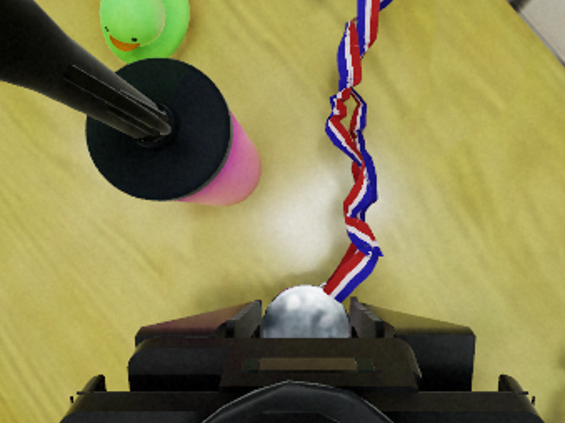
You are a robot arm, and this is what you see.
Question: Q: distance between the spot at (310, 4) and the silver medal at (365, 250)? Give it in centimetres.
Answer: Roughly 15.7 cm in a straight line.

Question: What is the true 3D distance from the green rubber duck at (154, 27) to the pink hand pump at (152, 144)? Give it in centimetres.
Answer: Approximately 12.9 cm.

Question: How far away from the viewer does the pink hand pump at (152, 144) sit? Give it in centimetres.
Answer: Its depth is about 14.7 cm.

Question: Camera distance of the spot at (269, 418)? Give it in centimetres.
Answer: Around 10.7 cm.

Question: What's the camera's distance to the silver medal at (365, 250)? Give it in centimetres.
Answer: 19.9 cm.

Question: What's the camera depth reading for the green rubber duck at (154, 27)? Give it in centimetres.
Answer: Close to 25.1 cm.

